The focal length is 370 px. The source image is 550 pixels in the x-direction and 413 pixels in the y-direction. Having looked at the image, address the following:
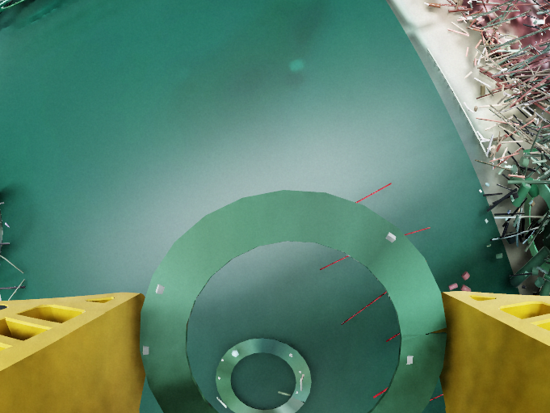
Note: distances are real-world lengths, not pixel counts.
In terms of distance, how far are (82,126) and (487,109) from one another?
328mm

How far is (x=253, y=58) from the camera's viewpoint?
10.34 inches

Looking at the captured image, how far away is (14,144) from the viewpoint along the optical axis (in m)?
0.265

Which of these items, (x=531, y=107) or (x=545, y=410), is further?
(x=531, y=107)

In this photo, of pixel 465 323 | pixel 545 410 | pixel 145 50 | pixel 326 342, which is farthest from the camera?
pixel 145 50

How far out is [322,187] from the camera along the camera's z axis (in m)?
0.253

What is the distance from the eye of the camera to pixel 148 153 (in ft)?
0.852

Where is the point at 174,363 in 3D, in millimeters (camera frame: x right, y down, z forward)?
(-22, 34, 74)

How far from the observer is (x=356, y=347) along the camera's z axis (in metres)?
0.244

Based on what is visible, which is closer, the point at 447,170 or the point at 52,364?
the point at 52,364

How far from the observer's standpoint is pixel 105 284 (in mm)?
253

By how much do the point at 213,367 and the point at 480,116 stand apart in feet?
0.917

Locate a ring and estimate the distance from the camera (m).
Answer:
(410, 398), 0.071 m

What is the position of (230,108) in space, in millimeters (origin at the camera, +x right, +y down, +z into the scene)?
(-33, -71, 260)

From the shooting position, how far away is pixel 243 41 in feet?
0.867

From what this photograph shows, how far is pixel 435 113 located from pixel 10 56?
15.34 inches

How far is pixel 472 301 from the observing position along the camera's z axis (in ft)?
0.222

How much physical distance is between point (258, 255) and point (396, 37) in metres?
0.200
